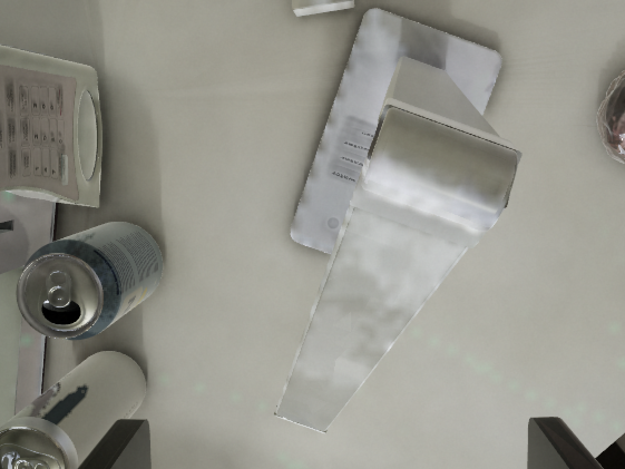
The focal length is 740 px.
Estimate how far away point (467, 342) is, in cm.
57.4
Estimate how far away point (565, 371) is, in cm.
57.5
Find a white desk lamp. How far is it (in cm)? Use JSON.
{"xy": [392, 182], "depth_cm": 17.0}
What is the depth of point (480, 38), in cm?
54.0
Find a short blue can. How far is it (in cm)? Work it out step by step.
Position in the image: (55, 286)
Edges: (73, 234), (106, 328)
Apparent size = √((106 − 73)² + (328 − 234)²) = 100 px
Real size ≈ 6.5 cm
Distance from the camera = focal length × real size ÷ apparent size = 740 × 6.5 ÷ 100 = 48.1 cm
